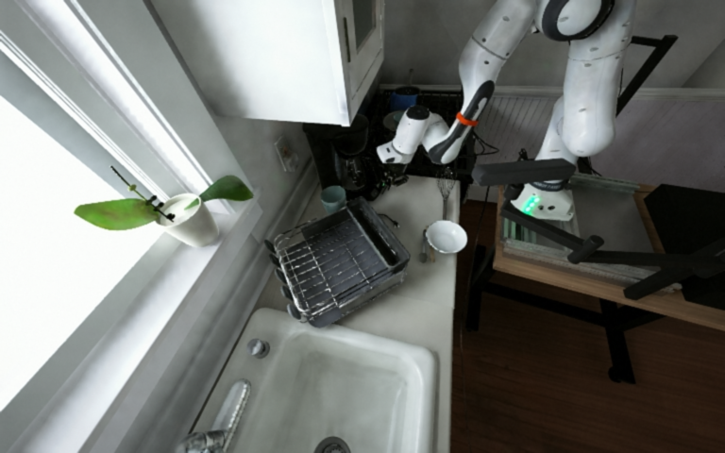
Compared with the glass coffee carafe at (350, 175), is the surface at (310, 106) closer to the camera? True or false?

True.

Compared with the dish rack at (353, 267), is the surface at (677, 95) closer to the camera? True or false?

False.

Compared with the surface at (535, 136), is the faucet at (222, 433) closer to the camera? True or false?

True.

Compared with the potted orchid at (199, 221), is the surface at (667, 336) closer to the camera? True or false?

False.

